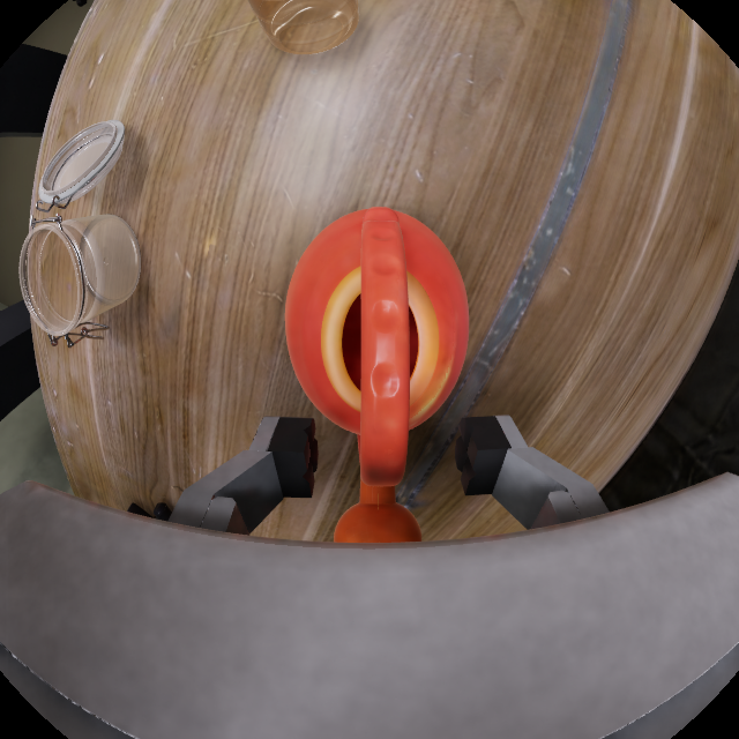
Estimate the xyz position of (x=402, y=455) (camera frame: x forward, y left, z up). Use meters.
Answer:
(0.108, -0.011, -0.029)

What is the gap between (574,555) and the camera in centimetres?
3.9

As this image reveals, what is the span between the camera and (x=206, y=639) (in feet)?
0.095

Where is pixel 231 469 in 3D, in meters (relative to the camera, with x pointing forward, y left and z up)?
(0.070, 0.032, -0.023)

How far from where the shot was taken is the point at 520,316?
23.5 cm

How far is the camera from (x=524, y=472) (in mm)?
73

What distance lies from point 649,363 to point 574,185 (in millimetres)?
200

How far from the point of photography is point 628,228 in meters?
0.195

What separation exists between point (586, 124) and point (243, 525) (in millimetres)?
306

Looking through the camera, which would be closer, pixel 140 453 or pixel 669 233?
pixel 669 233

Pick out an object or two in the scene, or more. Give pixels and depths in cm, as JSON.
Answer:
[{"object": "clear jar", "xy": [73, 280], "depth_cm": 19.8}, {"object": "red watering can", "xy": [394, 296], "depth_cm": 9.8}]

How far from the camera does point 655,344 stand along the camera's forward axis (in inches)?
9.55

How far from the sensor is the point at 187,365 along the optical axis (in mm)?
254

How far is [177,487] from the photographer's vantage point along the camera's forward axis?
1.083 feet

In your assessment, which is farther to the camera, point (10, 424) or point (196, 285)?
point (10, 424)

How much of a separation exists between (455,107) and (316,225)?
5.01 inches

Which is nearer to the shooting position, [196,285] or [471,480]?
[471,480]

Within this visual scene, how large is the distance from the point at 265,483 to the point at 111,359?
287 millimetres
